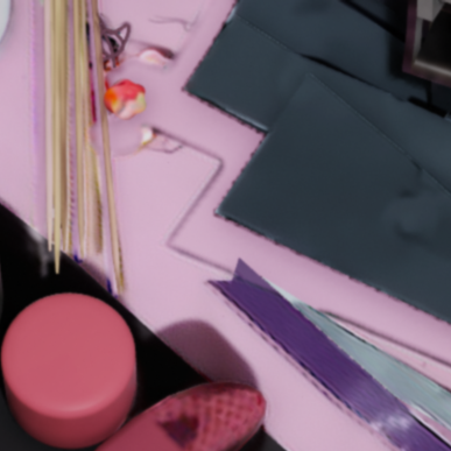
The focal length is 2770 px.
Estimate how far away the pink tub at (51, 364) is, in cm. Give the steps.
Actual size ≈ 7.0 cm
Opposite edges: (64, 293), (74, 449)
Size in the image = sqrt((74 - 64)^2 + (449 - 293)^2) = 156 px
Distance from the camera = focal length * actual size / size in the image = 2770 * 7.0 / 156 = 124.3 cm
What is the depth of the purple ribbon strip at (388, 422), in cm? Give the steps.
Actual size ≈ 1.7 cm
Opposite edges: (379, 433), (404, 405)
Size in the image = sqrt((404 - 379)^2 + (433 - 405)^2) = 38 px
Distance from the camera = focal length * actual size / size in the image = 2770 * 1.7 / 38 = 123.9 cm
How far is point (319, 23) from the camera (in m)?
1.302
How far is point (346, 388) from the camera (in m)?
1.254
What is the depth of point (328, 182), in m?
1.272
